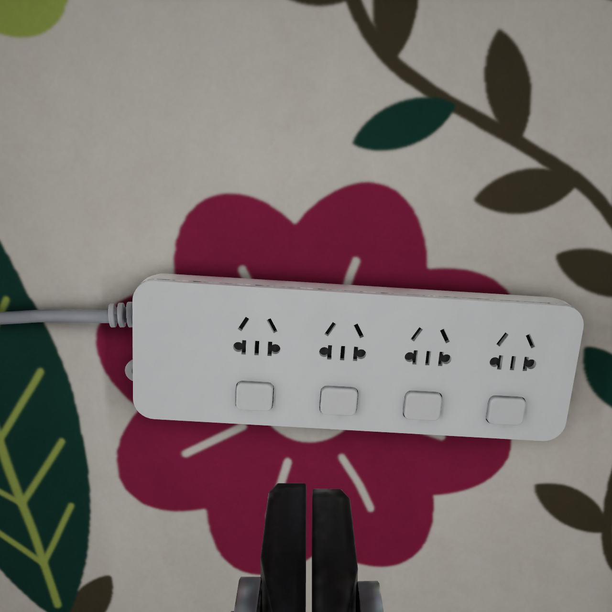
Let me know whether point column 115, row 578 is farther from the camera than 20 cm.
yes
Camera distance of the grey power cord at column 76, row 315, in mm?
around 318 mm
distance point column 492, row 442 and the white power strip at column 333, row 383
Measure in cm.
around 10.6 cm
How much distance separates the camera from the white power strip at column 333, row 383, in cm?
around 31.1 cm
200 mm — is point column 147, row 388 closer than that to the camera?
no
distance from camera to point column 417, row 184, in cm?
around 31.4 cm
